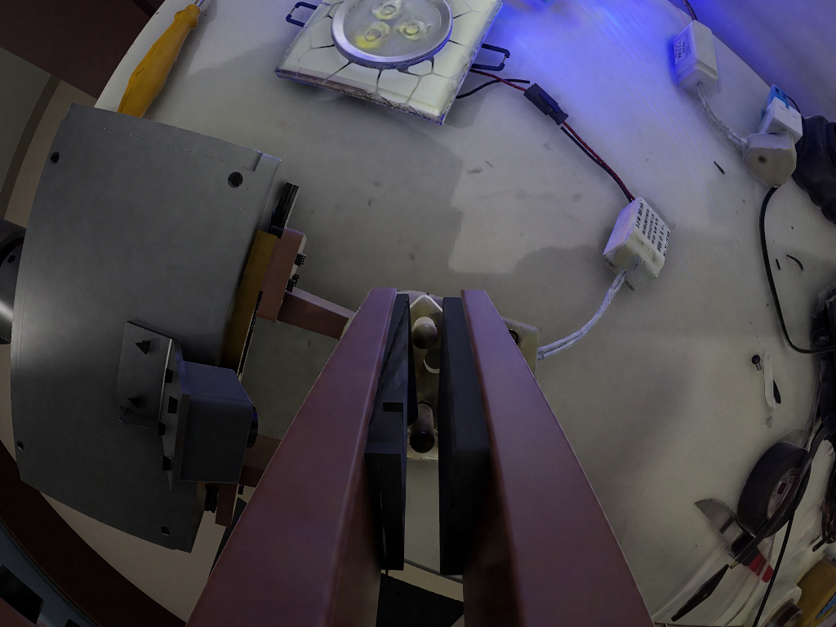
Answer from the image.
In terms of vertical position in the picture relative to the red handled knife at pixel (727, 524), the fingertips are further up.
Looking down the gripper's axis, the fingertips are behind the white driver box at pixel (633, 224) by 2.9 inches.
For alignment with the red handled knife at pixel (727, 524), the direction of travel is right.
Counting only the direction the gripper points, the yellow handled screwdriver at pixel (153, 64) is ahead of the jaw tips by 4.7 inches.
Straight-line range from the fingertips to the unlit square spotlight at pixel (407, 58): 5.3 inches.
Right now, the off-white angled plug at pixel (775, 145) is 8.6 inches from the gripper tips.
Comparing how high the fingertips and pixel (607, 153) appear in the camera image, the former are lower.
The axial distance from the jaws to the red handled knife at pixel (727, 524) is 1.2 inches.
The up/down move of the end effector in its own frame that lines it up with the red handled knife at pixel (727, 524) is 6.2 inches down.
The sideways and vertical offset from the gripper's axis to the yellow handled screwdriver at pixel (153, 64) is 6.0 inches left and 4.1 inches up.
